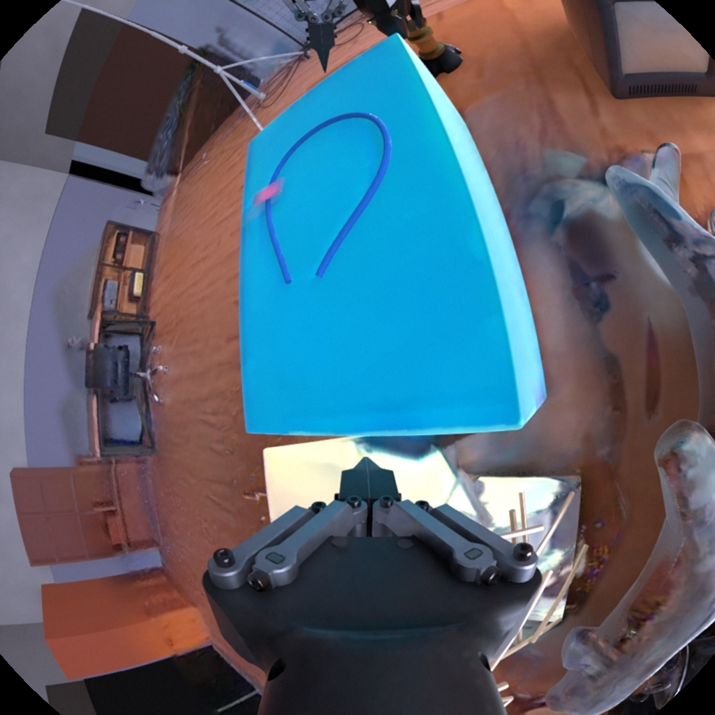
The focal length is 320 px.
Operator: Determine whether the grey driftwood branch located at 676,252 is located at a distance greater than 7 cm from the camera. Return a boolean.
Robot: True
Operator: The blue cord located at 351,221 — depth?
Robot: Close to 19.2 cm.
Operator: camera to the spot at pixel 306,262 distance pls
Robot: Somewhere near 22.0 cm.
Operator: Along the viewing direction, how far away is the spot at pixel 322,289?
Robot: Around 20.8 cm.
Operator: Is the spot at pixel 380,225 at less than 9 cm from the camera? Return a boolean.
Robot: False
